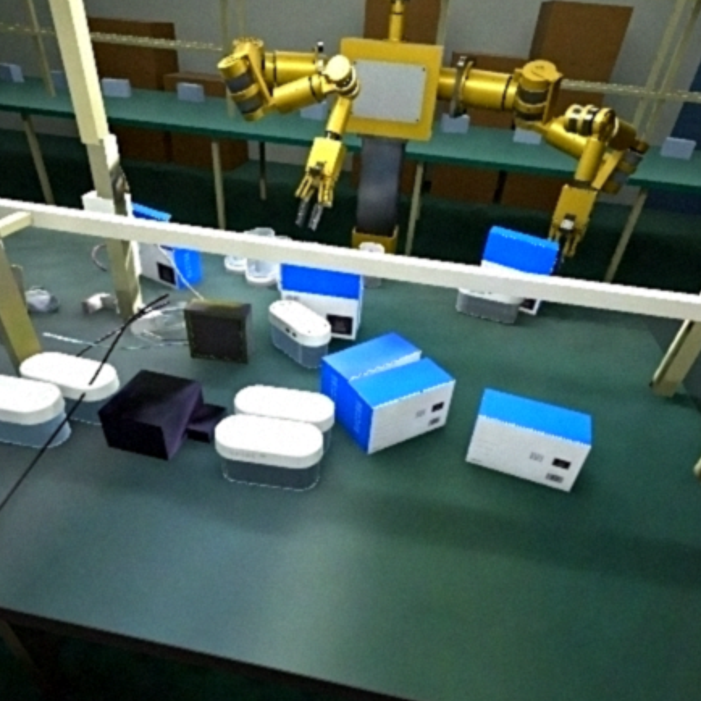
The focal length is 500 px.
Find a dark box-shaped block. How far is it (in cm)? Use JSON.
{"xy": [149, 430], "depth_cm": 83.4}
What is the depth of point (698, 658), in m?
0.66
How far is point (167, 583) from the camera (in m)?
0.69
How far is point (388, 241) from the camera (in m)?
1.83
